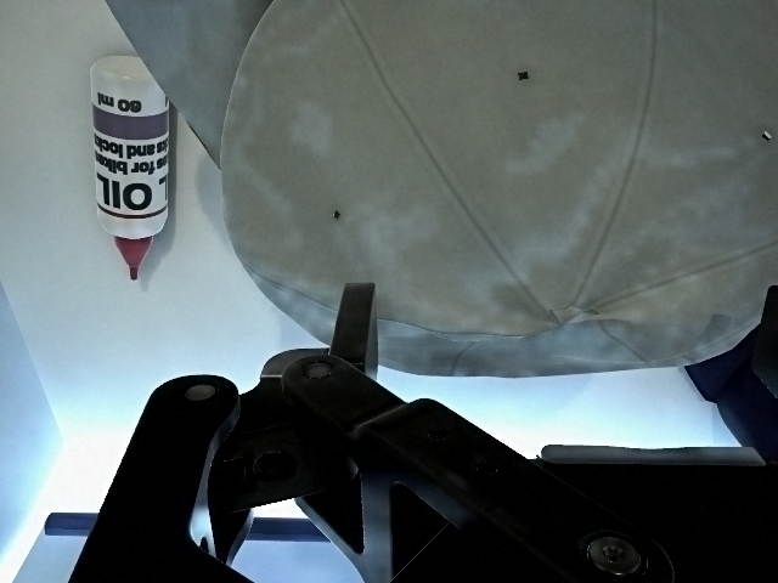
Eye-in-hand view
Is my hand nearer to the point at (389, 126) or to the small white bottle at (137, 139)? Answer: The point at (389, 126).
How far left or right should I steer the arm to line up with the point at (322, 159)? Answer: Left 6.0 cm.
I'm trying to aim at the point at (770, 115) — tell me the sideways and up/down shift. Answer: Right 4.8 cm; up 4.2 cm.
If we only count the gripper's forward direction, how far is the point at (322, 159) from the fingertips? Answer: 2.3 cm.
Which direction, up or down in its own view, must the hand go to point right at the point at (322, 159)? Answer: Up.
